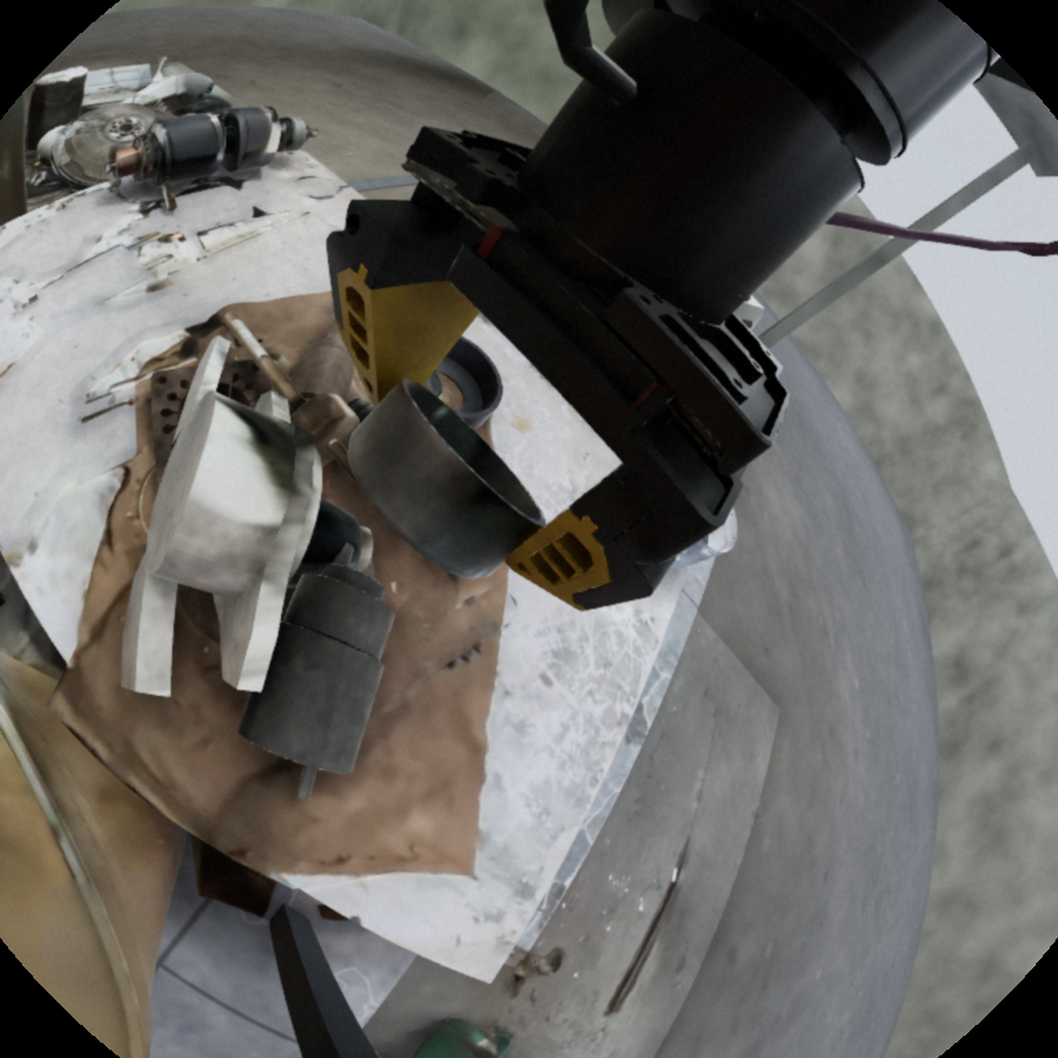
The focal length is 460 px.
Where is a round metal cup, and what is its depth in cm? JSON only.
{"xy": [458, 522], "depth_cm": 12.4}
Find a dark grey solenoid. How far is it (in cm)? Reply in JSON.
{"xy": [287, 719], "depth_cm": 13.8}
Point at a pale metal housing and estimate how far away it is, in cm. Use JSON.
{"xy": [280, 525], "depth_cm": 13.8}
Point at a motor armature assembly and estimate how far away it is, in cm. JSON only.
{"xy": [234, 149], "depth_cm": 25.0}
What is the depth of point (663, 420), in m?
0.083
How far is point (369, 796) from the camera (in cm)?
18.1
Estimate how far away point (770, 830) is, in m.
1.095
